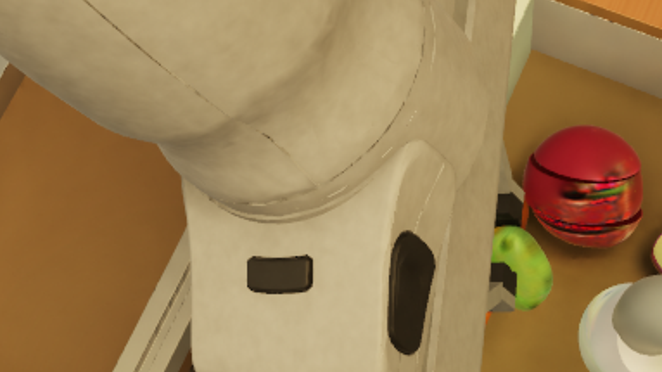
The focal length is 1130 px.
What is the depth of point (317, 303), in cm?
30.4
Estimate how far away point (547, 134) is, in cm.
61.3
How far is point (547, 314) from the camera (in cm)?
58.0
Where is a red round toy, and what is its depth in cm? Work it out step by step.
Pixel: (550, 187)
Endpoints: (522, 183), (641, 201)
Span in pixels = sqrt((641 - 522)^2 + (201 - 183)^2) = 120 px
Actual span: about 5.8 cm
Distance = focal length * actual span / span in pixels = 1130 * 5.8 / 120 = 54.6 cm
